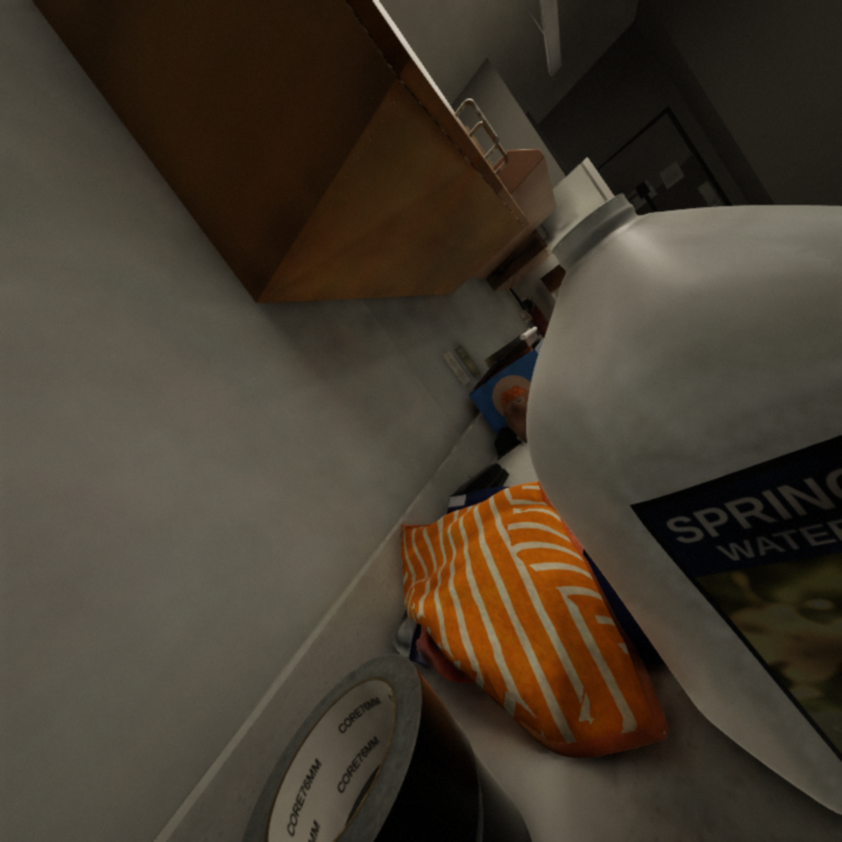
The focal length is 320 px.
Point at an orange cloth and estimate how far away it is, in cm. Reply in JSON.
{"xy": [499, 576], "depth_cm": 26.4}
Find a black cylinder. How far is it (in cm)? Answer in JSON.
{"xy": [510, 823], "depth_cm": 16.3}
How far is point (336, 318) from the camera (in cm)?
62.6
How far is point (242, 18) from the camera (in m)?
0.353
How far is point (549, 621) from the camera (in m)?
0.230
